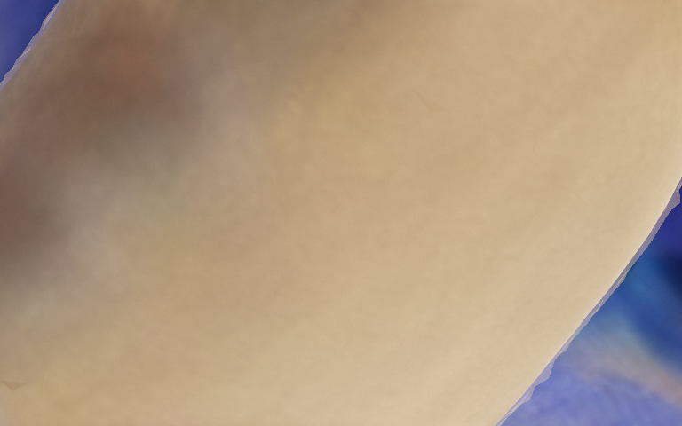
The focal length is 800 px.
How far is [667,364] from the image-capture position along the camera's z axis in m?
0.139

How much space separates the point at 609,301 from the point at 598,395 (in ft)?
0.067

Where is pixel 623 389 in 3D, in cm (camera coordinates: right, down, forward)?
(4.9, 3.0, 13.8)

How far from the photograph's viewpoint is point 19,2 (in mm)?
92

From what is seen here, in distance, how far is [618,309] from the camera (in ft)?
0.488

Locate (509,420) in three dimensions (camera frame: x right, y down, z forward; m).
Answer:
(0.029, 0.036, 0.138)

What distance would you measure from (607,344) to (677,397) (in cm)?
1.5

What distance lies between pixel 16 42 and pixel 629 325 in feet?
0.368

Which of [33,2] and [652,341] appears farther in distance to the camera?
[652,341]

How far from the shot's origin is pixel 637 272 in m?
0.150

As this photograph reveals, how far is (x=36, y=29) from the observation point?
3.69 inches

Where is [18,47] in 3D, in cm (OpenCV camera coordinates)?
(-3.8, -1.9, 9.4)

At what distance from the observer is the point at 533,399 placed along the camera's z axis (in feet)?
0.459

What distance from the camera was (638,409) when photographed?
134 mm

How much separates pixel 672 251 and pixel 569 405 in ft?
0.105

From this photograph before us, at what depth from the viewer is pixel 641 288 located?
0.490 feet

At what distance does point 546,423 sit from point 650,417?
17 mm

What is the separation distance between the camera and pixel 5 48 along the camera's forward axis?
94mm

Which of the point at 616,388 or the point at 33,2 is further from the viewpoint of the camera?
the point at 616,388

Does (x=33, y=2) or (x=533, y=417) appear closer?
(x=33, y=2)
